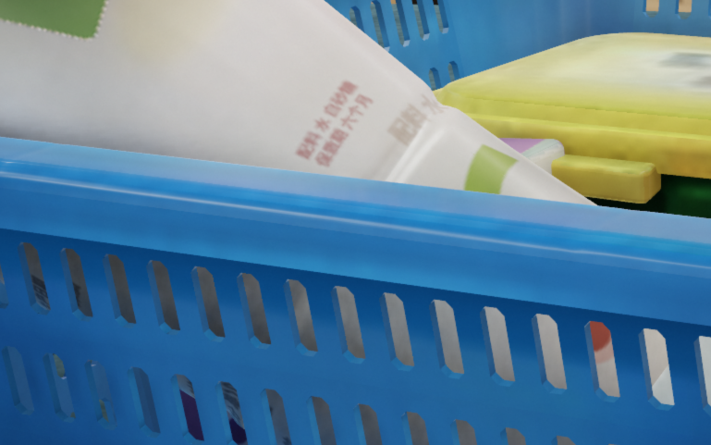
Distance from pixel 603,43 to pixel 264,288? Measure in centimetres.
21 centimeters
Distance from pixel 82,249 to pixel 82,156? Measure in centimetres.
2 centimeters
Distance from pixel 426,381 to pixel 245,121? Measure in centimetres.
6 centimeters
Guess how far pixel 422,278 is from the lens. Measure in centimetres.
36 centimeters
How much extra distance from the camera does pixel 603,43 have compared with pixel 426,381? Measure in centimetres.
21 centimeters
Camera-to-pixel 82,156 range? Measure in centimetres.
40 centimeters
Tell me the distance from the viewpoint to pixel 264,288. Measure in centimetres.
40 centimeters
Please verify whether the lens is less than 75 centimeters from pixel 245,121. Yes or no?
Yes
